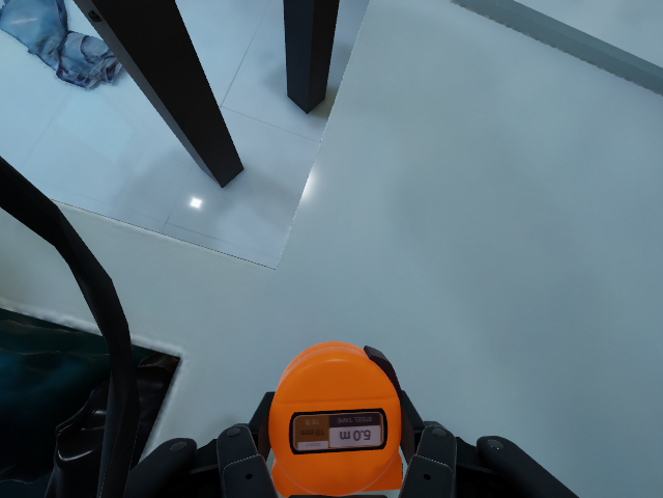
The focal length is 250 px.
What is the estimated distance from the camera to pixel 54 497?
0.301 m

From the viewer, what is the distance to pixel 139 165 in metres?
1.082

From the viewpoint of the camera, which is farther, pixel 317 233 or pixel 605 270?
pixel 605 270

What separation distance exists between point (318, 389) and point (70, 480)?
0.403 metres

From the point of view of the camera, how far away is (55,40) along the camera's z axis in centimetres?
110.3

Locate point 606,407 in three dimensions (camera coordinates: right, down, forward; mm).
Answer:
(312, 179, 281)

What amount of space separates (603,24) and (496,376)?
1.678 feet

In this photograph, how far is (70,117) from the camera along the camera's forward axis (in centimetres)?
107.8

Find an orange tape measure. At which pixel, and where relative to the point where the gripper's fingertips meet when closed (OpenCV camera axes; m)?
(354,385), offset (0.009, -0.024, -0.025)

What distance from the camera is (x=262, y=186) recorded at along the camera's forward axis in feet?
3.738

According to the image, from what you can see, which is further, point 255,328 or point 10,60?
point 10,60

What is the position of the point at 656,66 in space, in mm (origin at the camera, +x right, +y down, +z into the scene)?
(468, -262, 358)

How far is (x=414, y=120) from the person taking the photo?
1.029 ft

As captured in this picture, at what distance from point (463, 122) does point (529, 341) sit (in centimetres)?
27.7

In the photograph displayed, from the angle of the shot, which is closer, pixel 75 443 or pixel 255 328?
pixel 255 328

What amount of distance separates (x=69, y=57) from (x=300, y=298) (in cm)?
163.2

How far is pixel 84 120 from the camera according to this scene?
108.4 centimetres

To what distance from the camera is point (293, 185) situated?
116.0 centimetres
